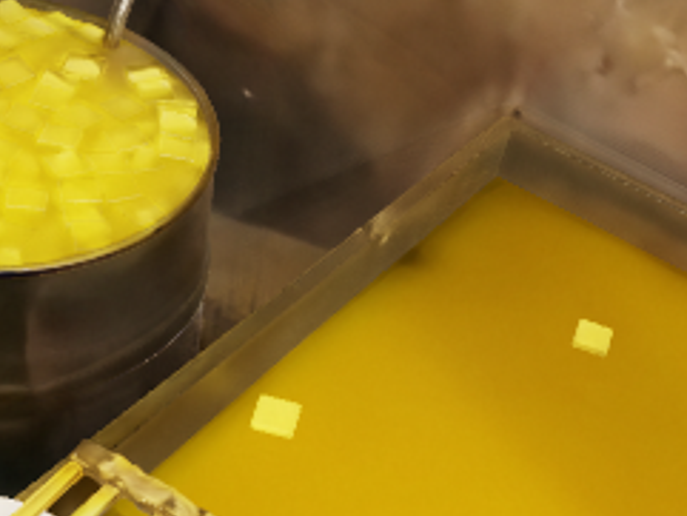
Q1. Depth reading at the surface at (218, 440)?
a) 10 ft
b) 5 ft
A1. b) 5 ft

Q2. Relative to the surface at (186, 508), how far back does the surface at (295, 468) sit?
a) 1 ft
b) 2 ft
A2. a) 1 ft

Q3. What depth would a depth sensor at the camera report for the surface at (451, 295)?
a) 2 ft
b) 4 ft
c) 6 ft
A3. c) 6 ft

